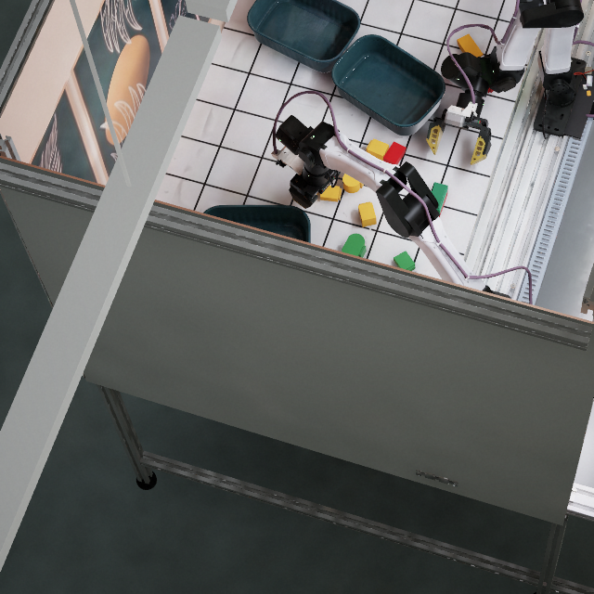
Prompt: What's the spatial distance between the teal container seen at (371,88) and the yellow-orange toy brick seen at (368,218)? Measure in m.
Response: 0.34 metres

Prompt: How far away does pixel (582,127) sit from the point where this was shot? Measure in m.
Response: 3.99 metres

Prompt: Estimate depth: the yellow-orange toy brick seen at (368,218). Measure in m.
Response: 3.90 metres

Prompt: Give me the depth of the teal container seen at (371,88). Measure in m.
Response: 4.07 metres

Prompt: What's the distance from my viewpoint to pixel (529,183)? Measure in m.
Response: 3.95 metres

Prompt: I'd like the distance from the camera to pixel (251,46). Measure in m.
Response: 4.14 metres

Prompt: Estimate the real-world distance between pixel (484,236) and pixel (582,127). Measure in m.
Response: 0.33 metres

Prompt: the depth at pixel (572,576)? Measure in m.
Response: 4.37 metres

